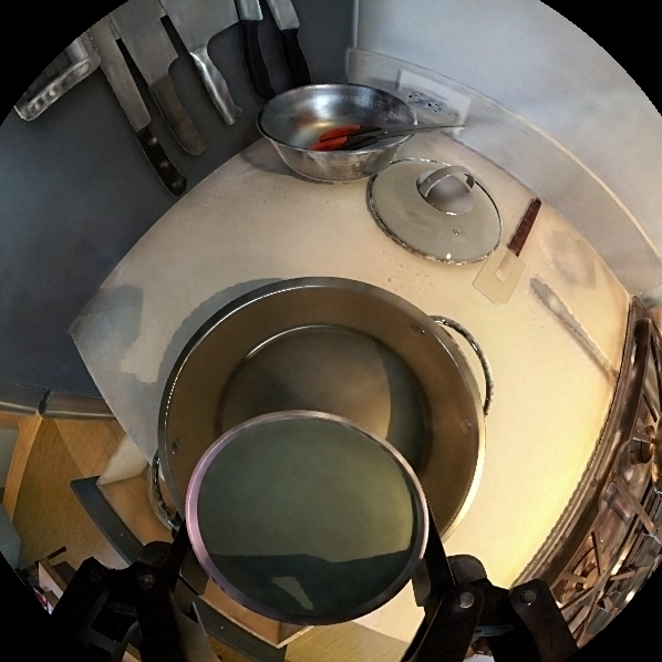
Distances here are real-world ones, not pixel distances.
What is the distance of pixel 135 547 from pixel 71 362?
46.5 cm

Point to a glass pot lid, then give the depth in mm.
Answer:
[441, 210], 265 mm

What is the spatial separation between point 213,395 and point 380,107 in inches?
16.57

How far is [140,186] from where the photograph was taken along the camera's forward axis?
245 millimetres

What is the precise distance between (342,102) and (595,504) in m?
0.63

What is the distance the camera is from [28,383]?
21.4 cm

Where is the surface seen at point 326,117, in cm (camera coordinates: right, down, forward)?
(-0.9, -32.6, 32.9)

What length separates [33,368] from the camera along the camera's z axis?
8.60 inches

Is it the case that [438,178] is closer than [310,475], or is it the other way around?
[310,475]

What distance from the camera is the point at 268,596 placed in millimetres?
56

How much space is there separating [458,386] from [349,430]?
0.403ft

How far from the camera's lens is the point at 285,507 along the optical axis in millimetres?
68

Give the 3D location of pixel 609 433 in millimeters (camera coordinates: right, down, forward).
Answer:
(361, 129, 202)

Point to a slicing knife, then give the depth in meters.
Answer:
[165, 174], 0.246 meters

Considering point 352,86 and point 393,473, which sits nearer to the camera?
point 393,473

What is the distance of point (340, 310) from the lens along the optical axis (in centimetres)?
21.6

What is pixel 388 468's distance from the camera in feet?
0.23

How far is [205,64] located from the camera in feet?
0.56

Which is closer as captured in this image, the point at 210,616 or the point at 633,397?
the point at 633,397
